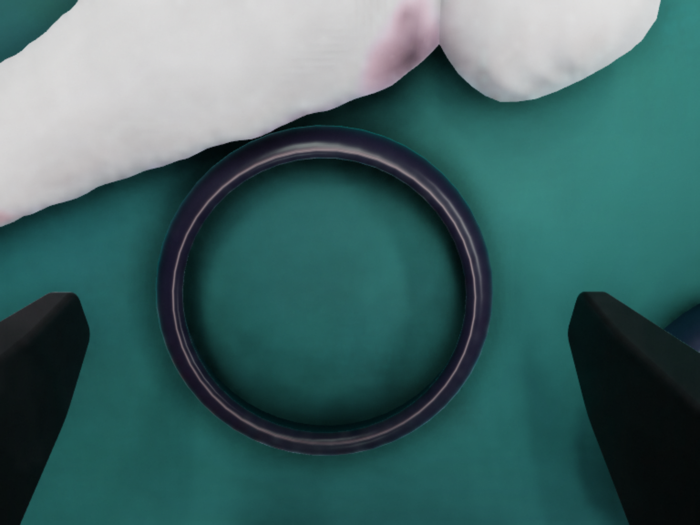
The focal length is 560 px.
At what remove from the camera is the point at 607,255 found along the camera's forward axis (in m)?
0.142

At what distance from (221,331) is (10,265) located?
5.5 cm

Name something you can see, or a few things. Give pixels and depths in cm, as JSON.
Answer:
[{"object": "dark ring", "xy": [349, 144], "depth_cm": 12.3}]

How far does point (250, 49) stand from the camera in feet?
0.318

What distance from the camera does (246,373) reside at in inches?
5.79

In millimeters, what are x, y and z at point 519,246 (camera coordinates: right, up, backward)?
(43, 4, -142)

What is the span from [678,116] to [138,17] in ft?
0.403

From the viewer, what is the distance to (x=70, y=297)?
9.4 centimetres

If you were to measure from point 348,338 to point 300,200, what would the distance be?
3.7 cm

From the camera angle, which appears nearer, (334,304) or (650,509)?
(650,509)

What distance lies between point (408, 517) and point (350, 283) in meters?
0.068

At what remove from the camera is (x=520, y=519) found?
15.5 centimetres

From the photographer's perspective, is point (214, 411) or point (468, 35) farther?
point (214, 411)

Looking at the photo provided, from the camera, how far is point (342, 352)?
0.480 feet

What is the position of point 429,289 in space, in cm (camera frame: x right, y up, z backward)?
(2.0, -0.7, -14.4)

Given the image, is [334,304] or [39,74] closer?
[39,74]

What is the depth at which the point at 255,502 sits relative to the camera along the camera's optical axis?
0.504 feet

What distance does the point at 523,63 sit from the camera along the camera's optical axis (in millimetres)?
104
